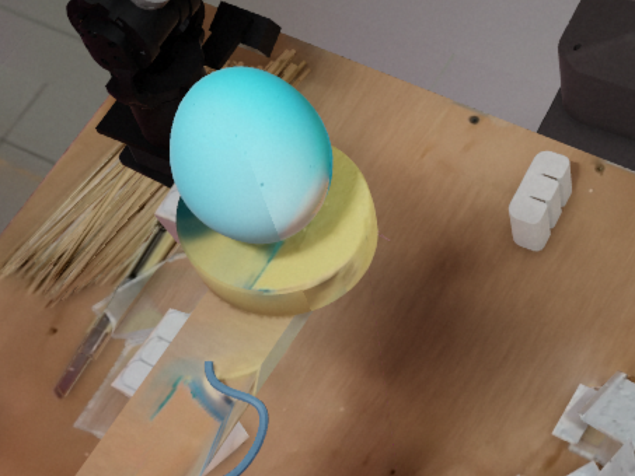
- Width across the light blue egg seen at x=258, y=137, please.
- 3.4 inches.
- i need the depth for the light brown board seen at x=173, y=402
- 32.0 inches.
